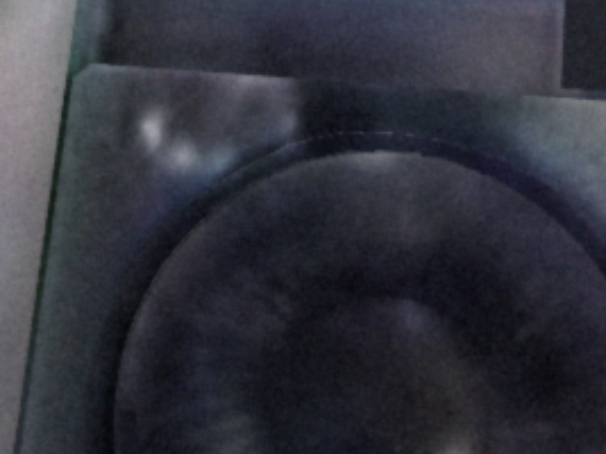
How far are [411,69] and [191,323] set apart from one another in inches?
1.37

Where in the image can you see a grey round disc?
(278, 380)

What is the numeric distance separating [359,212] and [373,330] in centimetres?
1.0

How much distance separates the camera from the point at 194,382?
0.104 m

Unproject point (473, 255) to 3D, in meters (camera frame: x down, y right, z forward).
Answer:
(0.002, 0.015, 0.105)

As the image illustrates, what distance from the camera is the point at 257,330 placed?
0.346 feet

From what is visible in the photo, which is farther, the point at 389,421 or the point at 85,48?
the point at 85,48

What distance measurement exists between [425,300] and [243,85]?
0.084ft

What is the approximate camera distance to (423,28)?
12.1 centimetres

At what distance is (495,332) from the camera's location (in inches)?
4.11

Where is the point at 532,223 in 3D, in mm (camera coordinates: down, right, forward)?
(0, 20, 106)

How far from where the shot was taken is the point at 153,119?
11.1cm

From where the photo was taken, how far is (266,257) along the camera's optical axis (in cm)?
10.6

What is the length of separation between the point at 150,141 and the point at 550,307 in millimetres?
38

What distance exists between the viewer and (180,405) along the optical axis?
0.104 meters

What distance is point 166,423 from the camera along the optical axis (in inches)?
4.10
